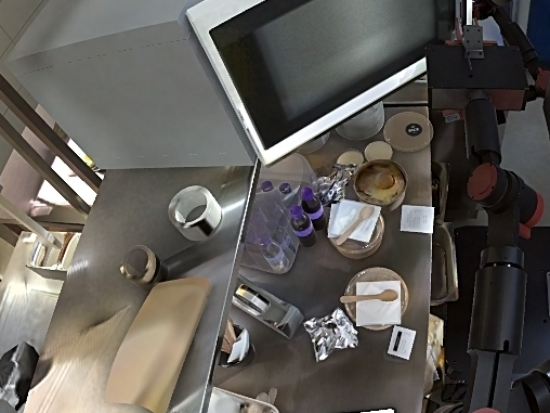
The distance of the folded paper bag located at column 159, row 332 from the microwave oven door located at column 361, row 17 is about 0.52 meters.
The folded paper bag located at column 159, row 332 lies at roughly 0.61 meters from the camera.
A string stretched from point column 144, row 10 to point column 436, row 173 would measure 1.17 meters.
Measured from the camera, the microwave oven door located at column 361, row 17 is 0.56 meters away.
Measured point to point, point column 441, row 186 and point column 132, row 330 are 1.16 meters apart.
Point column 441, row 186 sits 1.45 meters from the camera.
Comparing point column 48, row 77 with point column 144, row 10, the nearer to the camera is point column 144, row 10.
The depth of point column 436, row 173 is 1.43 meters.
